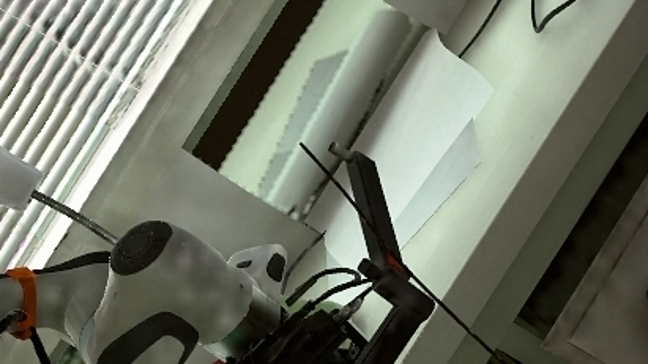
The point at (254, 153) is less than 5 m from camera, true? Answer yes or no. yes
Of the two, the point at (117, 297) and the point at (317, 260), which one is farther back? the point at (317, 260)
Checking: how far is the point at (156, 322) from the point at (254, 153) in m? approx. 0.69 m
Looking at this photo, is the point at (434, 188) farther from the camera than the point at (156, 322)? Answer yes or no. yes
Would the point at (160, 71) be more than 2 m from the camera in this shot? Answer yes or no. yes
If I'm looking through this camera, how far away is the point at (476, 123) in m? approx. 3.05 m
Work out how far the point at (117, 297) is from the point at (476, 123). (Unit: m) approx. 0.61 m
Roughly how far is the point at (160, 71) from the point at (317, 260) in the actual scene in m? approx. 0.31 m
